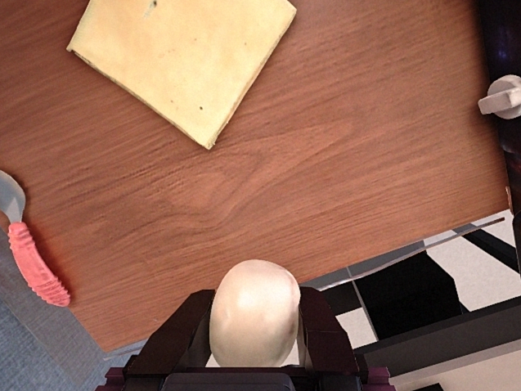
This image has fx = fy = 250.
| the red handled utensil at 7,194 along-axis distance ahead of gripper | 0.083 m |
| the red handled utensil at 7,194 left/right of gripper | Left |
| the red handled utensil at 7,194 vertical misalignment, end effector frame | 0.034 m up |
